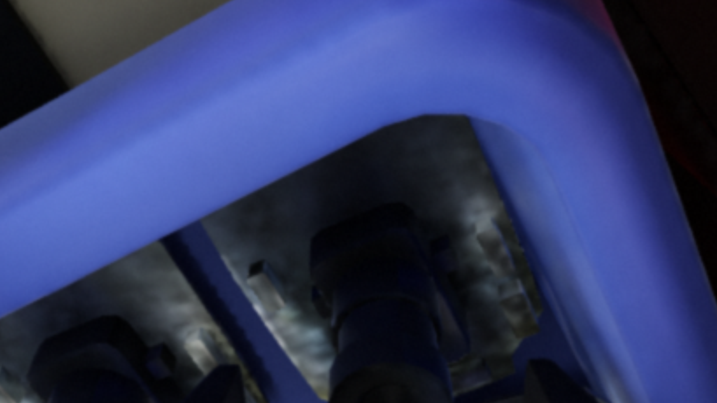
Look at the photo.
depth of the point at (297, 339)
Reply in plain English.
In camera coordinates, the point at (297, 339) has a depth of 14.8 cm.
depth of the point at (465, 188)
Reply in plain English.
In camera coordinates, the point at (465, 188) has a depth of 13.3 cm.
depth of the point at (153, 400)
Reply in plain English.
In camera coordinates, the point at (153, 400) has a depth of 14.5 cm.
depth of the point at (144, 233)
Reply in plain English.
In camera coordinates, the point at (144, 233) has a depth of 6.5 cm.
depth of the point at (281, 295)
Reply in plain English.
In camera coordinates, the point at (281, 295) has a depth of 14.0 cm.
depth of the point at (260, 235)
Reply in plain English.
In camera coordinates, the point at (260, 235) has a depth of 13.8 cm.
